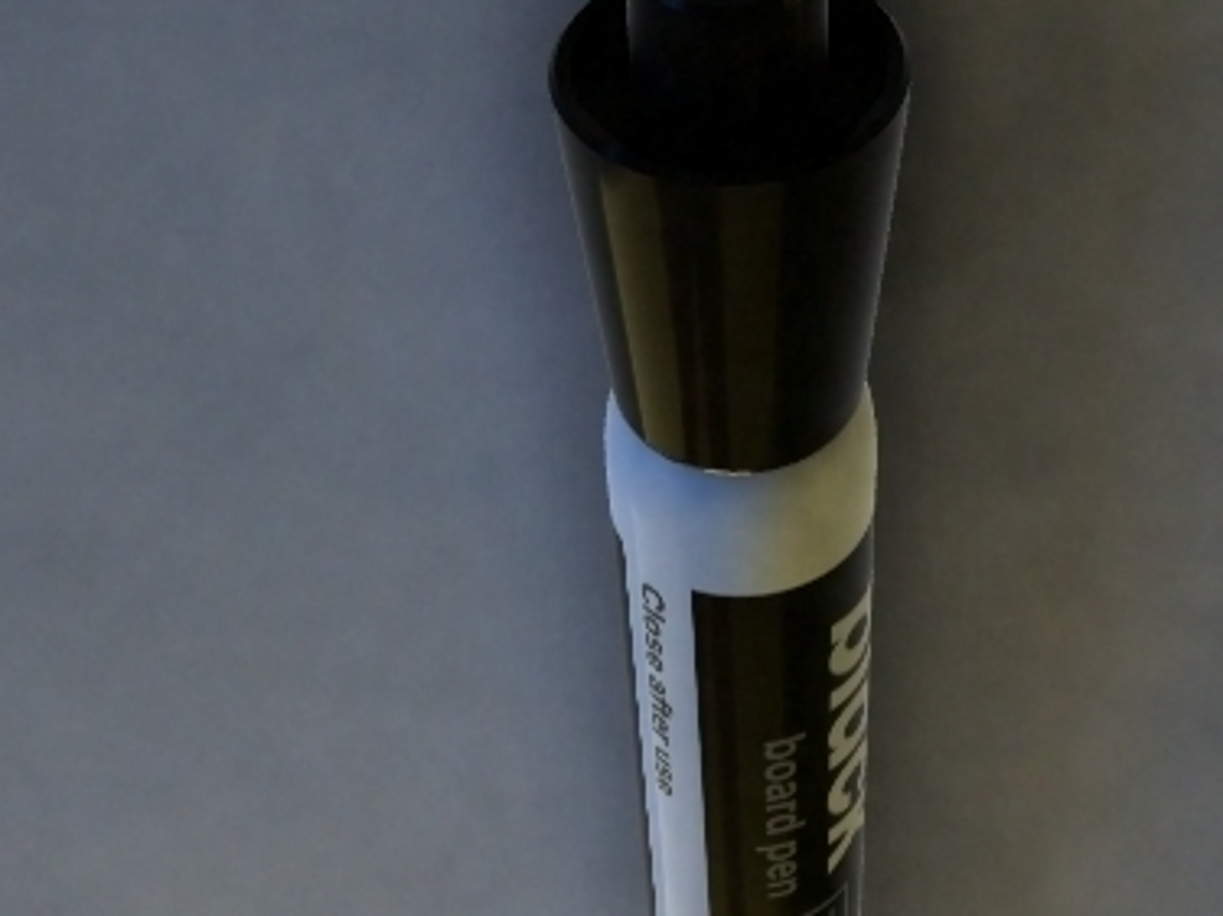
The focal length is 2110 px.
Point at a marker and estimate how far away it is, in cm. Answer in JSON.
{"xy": [728, 660], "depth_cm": 13.7}
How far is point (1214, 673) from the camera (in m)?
0.167
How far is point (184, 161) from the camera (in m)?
0.128
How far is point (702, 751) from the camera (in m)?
0.146
